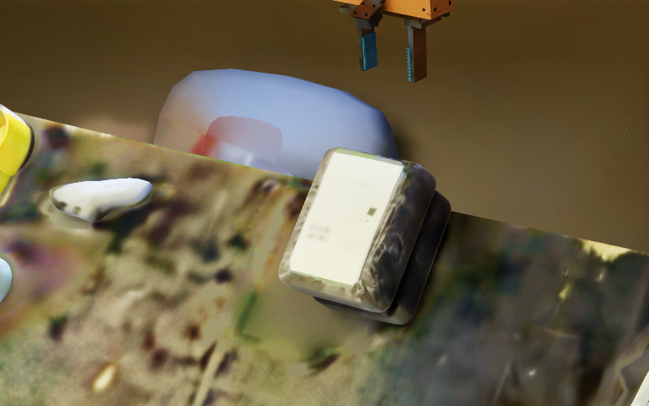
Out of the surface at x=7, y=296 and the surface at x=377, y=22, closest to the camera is the surface at x=377, y=22.
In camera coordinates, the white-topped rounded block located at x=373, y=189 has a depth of 302 centimetres.
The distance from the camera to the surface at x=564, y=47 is 404 centimetres.
